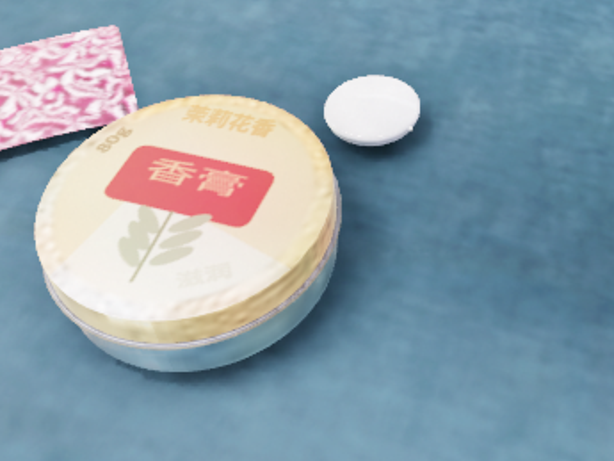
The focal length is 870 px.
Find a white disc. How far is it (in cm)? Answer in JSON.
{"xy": [381, 104], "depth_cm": 26.1}
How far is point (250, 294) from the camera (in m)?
0.196
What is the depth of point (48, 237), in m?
0.214
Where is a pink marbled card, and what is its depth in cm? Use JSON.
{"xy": [77, 98], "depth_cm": 28.8}
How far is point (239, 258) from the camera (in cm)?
20.3
